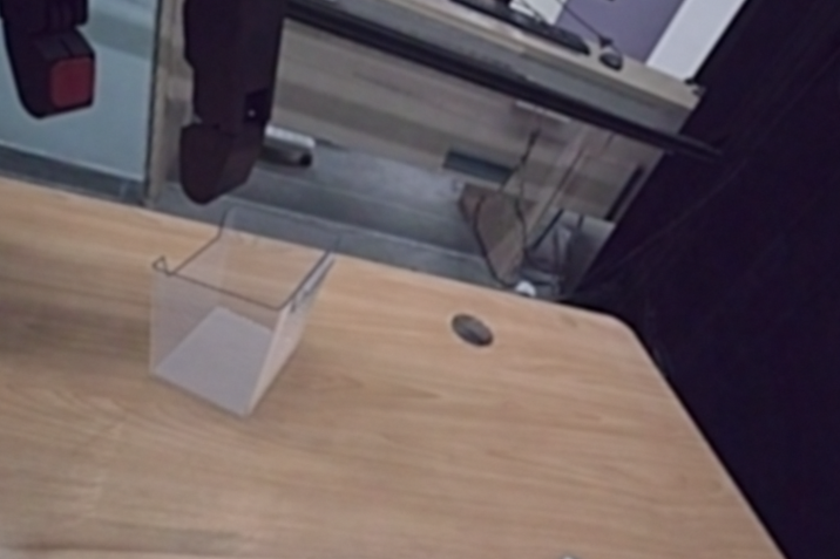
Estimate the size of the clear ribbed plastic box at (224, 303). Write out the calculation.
Actual size: about 14.7 cm
Edges: (184, 392), (266, 211)
Size in the image = sqrt((266 - 184)^2 + (392 - 211)^2) = 199 px
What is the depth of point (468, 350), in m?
0.535
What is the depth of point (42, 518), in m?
0.291
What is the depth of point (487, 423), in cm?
46.5
